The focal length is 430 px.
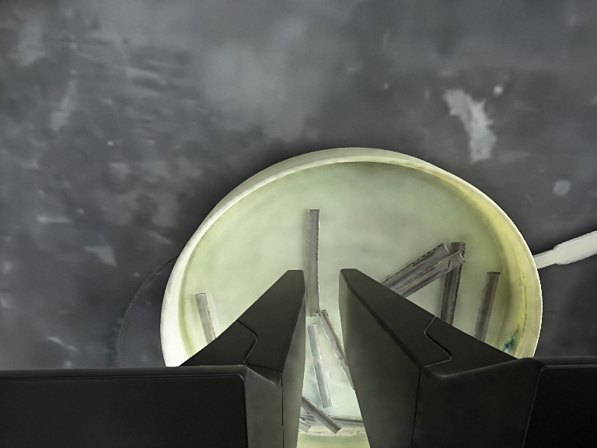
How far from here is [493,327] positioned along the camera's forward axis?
0.137 m

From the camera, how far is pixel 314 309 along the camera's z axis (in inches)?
5.21

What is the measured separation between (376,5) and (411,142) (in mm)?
36

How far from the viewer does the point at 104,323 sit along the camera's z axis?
136 mm

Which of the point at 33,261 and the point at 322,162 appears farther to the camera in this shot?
the point at 33,261

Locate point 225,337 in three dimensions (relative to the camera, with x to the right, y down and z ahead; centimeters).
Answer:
(-1.2, 1.8, 6.7)

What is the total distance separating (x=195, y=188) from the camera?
121 mm

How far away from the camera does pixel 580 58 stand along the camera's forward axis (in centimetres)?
11.1

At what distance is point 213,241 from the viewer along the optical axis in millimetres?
124

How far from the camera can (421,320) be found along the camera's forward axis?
73 millimetres

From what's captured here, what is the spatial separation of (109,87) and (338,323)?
0.094 metres

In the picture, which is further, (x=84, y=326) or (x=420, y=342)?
(x=84, y=326)

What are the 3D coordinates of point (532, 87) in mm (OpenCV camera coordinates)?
(62, -36, 114)

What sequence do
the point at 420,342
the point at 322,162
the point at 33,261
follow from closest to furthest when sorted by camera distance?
the point at 420,342, the point at 322,162, the point at 33,261

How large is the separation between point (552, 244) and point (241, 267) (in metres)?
0.094

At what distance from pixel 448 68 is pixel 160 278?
101 mm

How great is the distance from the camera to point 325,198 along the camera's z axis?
120 mm
